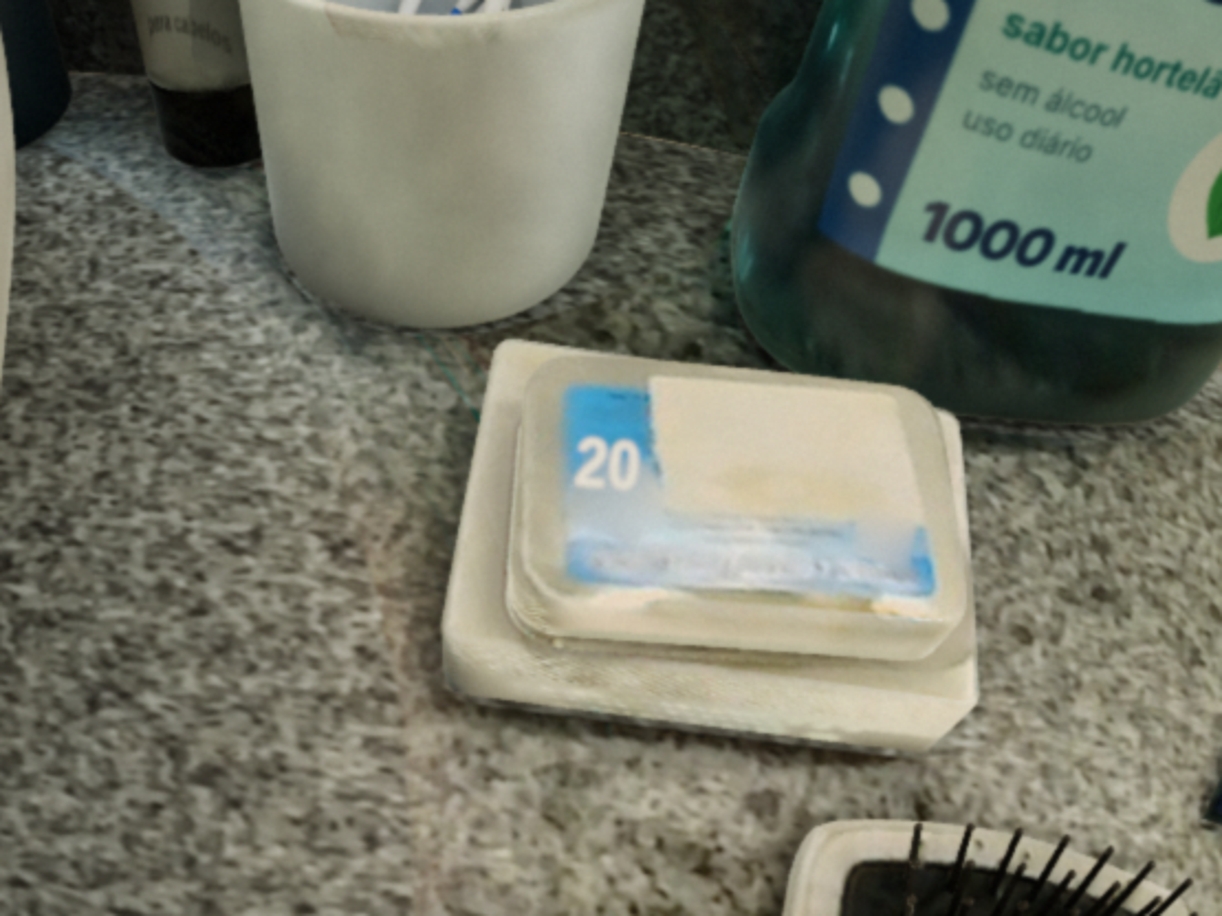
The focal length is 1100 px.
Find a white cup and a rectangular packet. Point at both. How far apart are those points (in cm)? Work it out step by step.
White cup: pixel (410, 208), depth ≈ 20.5 cm
Rectangular packet: pixel (831, 529), depth ≈ 18.1 cm
Offset in the image plane ≈ 10.0 cm
Depth offset = 20.5 − 18.1 = 2.4 cm
Total distance = √(offset in the image plane² + depth offset²) = √(10.0² + 2.4²) = 10.3 cm
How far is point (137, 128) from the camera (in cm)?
26.6
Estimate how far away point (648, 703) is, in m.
0.20
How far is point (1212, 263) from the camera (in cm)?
19.9
